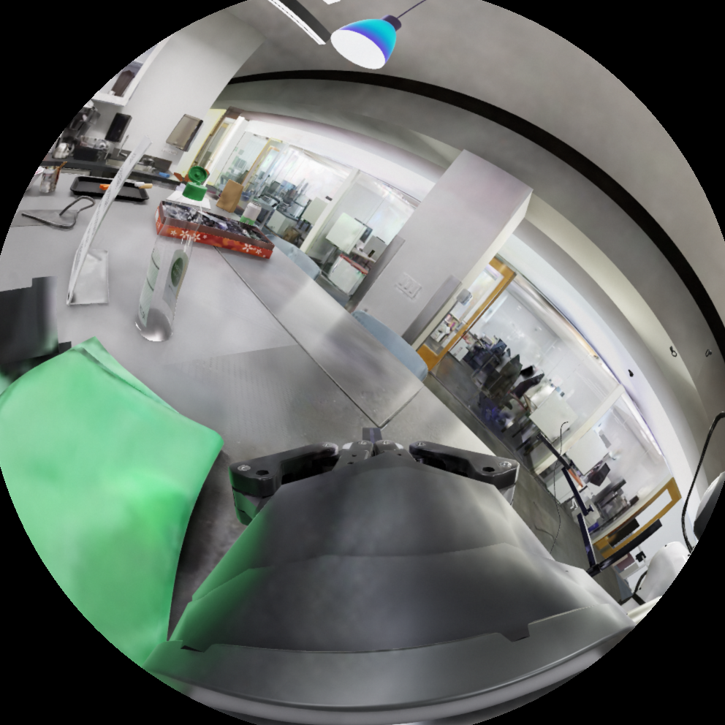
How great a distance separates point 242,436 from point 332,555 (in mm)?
315

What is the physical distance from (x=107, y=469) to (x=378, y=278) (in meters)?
1.955

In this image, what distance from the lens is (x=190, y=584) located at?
12.9cm

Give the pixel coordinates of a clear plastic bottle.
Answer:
[168, 281]

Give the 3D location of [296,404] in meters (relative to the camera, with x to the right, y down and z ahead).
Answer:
(-0.104, 0.066, 0.398)

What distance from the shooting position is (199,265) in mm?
521

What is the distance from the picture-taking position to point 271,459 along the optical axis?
0.107 metres

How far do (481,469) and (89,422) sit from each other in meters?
0.297

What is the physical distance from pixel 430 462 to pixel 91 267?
594 mm

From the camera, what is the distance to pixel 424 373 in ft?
3.958

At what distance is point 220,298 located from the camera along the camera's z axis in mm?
480

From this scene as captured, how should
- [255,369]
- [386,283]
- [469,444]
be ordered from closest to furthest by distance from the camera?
[255,369]
[469,444]
[386,283]

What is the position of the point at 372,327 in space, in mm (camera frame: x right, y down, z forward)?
(48, -174, 1278)

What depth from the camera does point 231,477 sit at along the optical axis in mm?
91

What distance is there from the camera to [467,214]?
4.997 ft

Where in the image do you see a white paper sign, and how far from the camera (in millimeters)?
[88,271], 259 millimeters

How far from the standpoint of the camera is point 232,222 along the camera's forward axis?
29.96 inches

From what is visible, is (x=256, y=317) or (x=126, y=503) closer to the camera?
(x=126, y=503)

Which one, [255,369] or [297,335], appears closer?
[255,369]
